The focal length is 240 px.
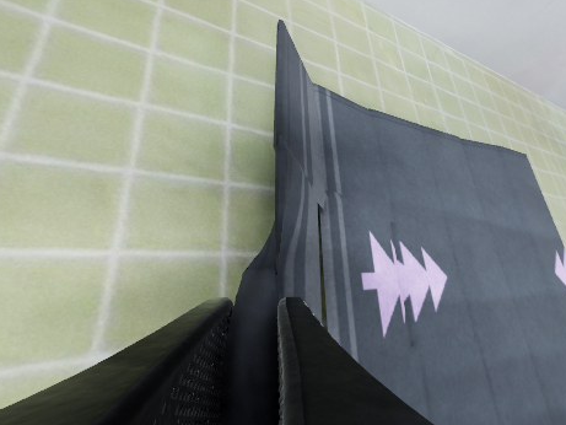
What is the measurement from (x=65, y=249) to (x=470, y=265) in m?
0.265

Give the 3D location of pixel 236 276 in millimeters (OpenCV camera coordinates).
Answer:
(-24, 31, 130)

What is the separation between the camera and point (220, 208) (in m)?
0.135

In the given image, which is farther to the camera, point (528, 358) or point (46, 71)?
point (528, 358)

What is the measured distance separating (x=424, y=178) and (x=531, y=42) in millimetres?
342

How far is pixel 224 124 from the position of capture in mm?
147

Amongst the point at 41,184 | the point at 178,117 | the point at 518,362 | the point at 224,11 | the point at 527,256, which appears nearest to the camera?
the point at 41,184

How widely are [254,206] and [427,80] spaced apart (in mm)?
274

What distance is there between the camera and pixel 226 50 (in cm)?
16.1

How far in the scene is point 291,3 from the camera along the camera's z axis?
0.663 feet

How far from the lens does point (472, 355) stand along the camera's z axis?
0.179 m

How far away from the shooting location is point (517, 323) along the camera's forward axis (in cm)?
21.0

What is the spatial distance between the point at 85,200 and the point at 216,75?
105 mm

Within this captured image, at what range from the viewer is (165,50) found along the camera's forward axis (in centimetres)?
14.2

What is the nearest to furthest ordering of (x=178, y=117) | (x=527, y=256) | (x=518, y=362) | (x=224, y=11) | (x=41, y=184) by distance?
(x=41, y=184) < (x=178, y=117) < (x=224, y=11) < (x=518, y=362) < (x=527, y=256)

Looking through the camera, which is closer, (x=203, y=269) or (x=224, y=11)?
(x=203, y=269)

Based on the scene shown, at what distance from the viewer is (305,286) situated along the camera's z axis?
106 millimetres

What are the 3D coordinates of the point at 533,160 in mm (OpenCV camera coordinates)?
(359, -79, 338)

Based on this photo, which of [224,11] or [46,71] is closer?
[46,71]

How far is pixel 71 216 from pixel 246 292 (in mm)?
94

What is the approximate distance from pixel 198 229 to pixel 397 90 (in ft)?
0.778

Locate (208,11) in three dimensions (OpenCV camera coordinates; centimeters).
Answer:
(-5.4, -14.6, 16.2)

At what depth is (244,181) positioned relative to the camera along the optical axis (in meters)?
0.144
